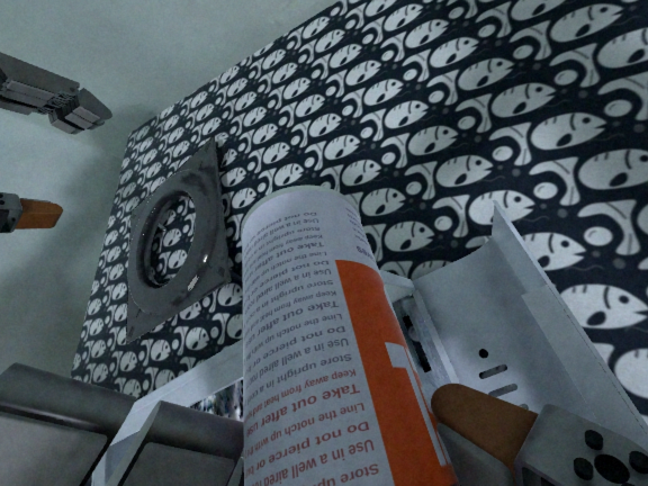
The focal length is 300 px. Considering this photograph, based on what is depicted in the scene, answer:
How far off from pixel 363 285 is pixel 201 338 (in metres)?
0.32

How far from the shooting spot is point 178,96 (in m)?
0.63

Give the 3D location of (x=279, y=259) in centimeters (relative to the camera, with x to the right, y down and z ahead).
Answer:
(-1.6, 0.6, 12.1)

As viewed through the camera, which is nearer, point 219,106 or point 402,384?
point 402,384

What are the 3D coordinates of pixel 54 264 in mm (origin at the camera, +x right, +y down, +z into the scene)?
(-540, 45, 700)

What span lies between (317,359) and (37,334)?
0.79 m

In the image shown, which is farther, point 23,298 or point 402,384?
point 23,298

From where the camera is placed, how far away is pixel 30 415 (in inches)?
3.18

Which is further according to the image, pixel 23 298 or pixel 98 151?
pixel 98 151

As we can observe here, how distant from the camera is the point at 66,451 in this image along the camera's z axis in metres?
0.08

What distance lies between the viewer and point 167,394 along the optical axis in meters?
0.26

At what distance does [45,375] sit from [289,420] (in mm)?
63

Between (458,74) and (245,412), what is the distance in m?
0.29

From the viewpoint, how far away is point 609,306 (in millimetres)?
152

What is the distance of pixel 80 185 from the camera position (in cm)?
76.4

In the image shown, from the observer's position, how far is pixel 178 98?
0.64 metres

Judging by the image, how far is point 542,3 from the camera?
0.703ft
